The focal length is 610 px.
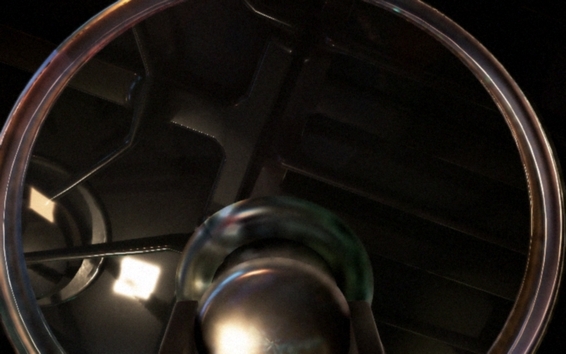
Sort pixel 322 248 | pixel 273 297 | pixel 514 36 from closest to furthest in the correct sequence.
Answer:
pixel 273 297 → pixel 322 248 → pixel 514 36

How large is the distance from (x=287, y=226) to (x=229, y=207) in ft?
0.06

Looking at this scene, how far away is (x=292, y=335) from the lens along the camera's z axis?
6.30 inches

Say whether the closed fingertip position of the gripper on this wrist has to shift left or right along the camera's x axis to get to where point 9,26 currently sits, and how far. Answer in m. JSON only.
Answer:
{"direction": "left", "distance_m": 0.138}

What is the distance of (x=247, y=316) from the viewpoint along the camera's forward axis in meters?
0.16

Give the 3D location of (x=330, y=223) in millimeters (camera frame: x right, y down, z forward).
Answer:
(14, 14, 179)

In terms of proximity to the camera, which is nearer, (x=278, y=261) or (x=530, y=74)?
(x=278, y=261)

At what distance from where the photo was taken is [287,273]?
0.16 m

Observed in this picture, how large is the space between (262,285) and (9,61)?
0.761 ft

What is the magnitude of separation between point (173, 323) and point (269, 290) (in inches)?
1.04

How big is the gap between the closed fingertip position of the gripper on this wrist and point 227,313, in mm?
23

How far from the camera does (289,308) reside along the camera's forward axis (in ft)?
0.52

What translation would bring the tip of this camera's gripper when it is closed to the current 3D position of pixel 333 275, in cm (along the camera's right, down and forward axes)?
(1.7, -1.4, 0.4)

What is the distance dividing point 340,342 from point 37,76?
0.12 metres

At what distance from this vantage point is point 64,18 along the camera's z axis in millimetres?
341

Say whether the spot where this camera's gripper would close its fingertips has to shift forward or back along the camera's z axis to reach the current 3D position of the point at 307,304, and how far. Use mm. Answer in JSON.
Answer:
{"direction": "back", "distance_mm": 20}

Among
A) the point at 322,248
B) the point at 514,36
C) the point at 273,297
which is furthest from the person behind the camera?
the point at 514,36

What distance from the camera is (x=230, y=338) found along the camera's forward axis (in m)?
0.16

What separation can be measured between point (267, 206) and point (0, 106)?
0.24m

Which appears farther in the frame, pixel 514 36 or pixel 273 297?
pixel 514 36

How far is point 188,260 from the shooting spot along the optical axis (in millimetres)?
183

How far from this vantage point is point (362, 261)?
0.602ft

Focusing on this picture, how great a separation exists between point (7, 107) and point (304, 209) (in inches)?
9.76

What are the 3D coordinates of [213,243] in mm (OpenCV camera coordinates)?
(-20, 19, 179)

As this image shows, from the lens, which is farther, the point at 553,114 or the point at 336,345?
the point at 553,114

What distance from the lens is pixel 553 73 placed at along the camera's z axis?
0.35m

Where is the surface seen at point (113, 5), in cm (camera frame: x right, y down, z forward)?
(-4.9, -4.9, 17.7)
